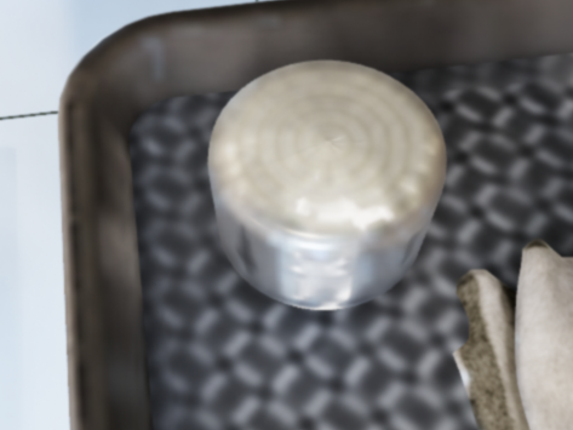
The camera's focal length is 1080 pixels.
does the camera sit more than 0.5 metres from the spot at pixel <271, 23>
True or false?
false

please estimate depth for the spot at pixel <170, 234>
0.237 metres

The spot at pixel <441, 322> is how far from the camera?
0.227 metres

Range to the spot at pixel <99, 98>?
0.242 metres

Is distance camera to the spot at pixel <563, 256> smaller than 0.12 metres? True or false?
false

